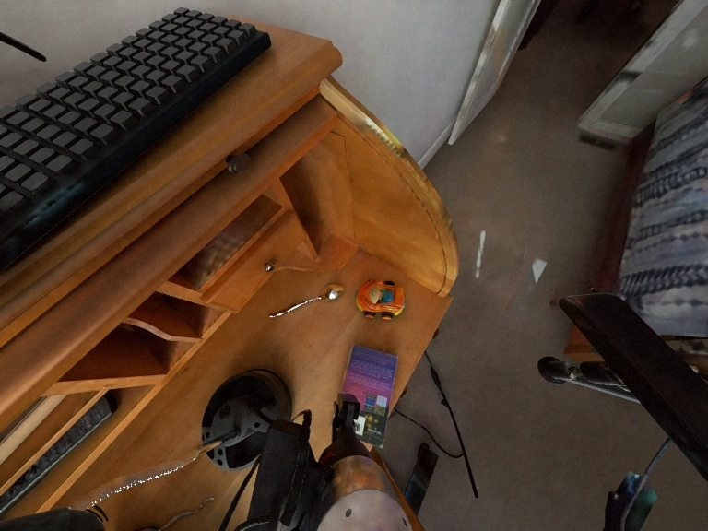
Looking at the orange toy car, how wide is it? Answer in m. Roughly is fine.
Approximately 0.07 m.

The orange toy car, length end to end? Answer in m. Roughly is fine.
Approximately 0.12 m.

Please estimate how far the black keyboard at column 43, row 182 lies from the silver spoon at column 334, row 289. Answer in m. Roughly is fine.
Approximately 0.44 m.

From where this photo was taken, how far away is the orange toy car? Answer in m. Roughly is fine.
Approximately 0.50 m.

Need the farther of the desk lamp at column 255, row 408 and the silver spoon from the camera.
The silver spoon.

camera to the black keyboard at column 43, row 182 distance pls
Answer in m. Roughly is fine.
Approximately 0.15 m.

